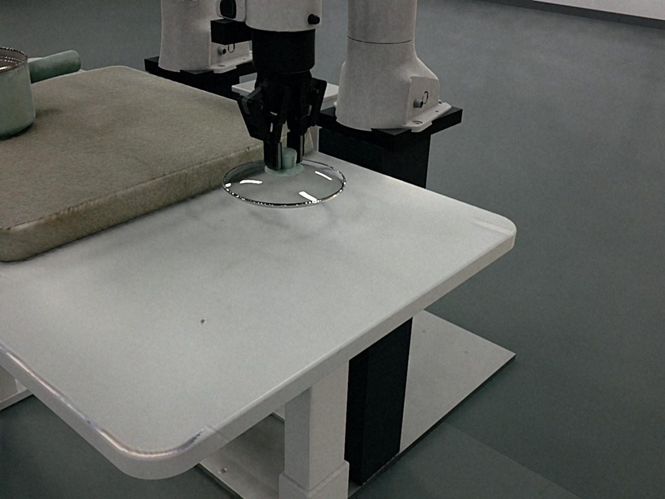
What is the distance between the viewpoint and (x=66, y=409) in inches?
24.04

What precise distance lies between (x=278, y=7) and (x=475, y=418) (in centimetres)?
125.4

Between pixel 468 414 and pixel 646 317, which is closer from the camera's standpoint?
pixel 468 414

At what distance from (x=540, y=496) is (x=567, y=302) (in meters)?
0.836

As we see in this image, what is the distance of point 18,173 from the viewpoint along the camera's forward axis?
36.34 inches

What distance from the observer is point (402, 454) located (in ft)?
5.381

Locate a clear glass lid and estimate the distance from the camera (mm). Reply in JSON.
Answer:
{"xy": [329, 185], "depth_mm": 908}

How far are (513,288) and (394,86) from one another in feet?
4.270

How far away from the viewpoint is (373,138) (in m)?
1.195

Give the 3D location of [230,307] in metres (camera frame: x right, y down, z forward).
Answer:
(-0.105, 0.060, 0.747)

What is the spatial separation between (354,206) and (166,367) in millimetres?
401

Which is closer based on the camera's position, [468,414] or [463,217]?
[463,217]

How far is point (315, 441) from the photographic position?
866mm

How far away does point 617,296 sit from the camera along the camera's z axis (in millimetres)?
2293

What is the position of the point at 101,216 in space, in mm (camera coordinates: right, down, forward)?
(-280, -40, 875)

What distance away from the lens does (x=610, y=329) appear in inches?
83.60

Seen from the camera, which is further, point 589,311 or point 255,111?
point 589,311

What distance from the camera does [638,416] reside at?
1790mm
